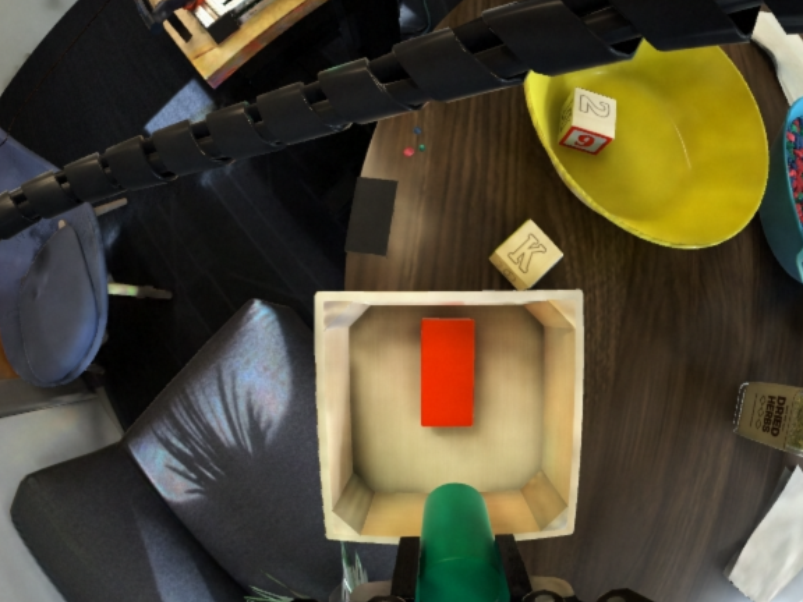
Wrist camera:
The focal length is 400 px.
From the TCP, which is closer: the small wooden cube at x=534, y=251 or the spice jar at x=802, y=408? the small wooden cube
Say the depth of the napkin at x=788, y=548. Use centimeters. 21.1 cm
Could you work out how far sideways the hand has to go to line up with the napkin at x=788, y=548? Use centimeters. 33.0 cm to the right
camera view, up or down, to get the fingers pointed at the napkin at x=788, y=548 down
